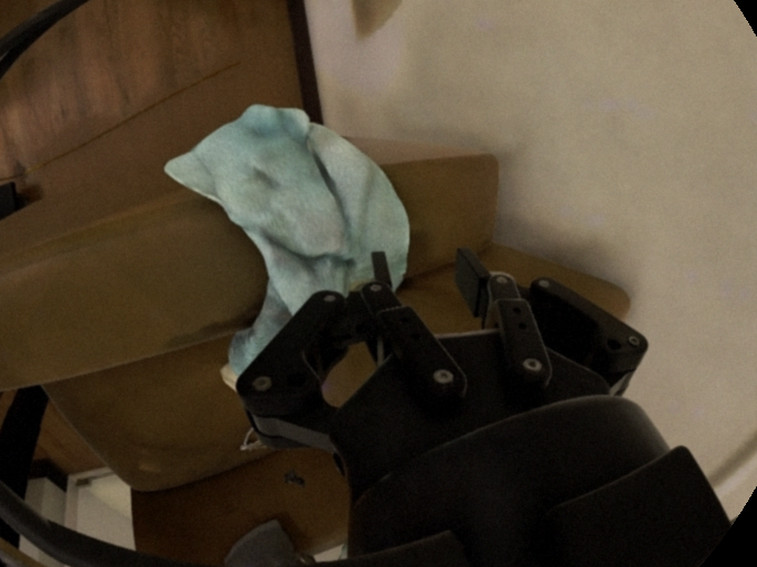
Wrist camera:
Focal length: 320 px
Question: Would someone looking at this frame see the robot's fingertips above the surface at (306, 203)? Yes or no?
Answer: No

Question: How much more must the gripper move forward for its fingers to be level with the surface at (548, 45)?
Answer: Approx. 5.5 inches

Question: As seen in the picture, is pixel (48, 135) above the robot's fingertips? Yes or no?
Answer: Yes

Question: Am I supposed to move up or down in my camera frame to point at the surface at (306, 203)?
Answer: Up

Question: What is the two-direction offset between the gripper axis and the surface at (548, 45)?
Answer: Right by 6.2 inches, up by 6.9 inches

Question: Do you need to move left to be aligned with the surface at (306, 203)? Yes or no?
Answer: Yes

